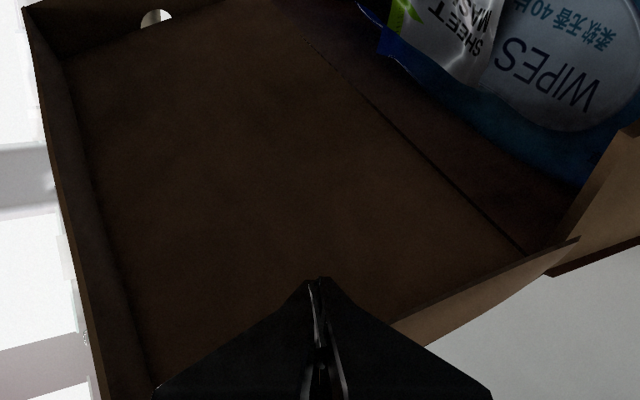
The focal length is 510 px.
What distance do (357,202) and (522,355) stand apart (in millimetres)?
182

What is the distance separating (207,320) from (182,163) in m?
0.093

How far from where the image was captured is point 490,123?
0.266 metres

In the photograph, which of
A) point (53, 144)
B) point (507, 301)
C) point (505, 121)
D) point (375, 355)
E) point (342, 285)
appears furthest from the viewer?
point (507, 301)

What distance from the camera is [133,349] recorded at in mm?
185

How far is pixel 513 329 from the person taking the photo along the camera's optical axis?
1.096 feet

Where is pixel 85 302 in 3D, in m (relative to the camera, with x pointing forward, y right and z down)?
(0.165, -0.076, 0.033)

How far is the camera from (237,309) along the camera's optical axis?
20.0 cm

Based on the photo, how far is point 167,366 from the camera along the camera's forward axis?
0.617 feet

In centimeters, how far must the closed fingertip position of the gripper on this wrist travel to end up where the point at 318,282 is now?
1.1

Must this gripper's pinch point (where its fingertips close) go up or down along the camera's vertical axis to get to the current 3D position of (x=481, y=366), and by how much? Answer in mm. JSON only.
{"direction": "down", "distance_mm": 89}

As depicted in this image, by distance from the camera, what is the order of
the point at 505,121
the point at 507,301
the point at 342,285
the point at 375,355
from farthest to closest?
the point at 507,301, the point at 505,121, the point at 342,285, the point at 375,355

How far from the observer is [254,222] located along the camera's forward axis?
22.9 centimetres

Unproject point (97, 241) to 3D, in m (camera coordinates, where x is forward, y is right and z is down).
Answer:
(0.216, -0.094, 0.017)

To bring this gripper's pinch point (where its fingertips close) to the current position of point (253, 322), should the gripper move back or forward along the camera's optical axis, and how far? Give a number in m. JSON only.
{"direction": "forward", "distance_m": 0.048}

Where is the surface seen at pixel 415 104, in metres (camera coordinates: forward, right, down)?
(0.283, 0.053, -0.053)

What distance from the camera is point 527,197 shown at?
0.231m

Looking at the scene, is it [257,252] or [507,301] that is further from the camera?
[507,301]

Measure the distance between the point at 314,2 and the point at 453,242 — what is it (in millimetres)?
256

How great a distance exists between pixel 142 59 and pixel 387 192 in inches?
7.74

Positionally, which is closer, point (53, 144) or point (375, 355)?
point (375, 355)

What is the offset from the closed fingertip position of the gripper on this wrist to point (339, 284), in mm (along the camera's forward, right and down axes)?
(55, 7, 4)

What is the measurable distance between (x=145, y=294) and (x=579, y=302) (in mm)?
233

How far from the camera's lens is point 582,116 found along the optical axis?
231 millimetres

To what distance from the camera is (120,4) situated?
344mm

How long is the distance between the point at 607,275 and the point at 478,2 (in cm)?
15.7

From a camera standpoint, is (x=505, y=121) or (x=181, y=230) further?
(x=505, y=121)
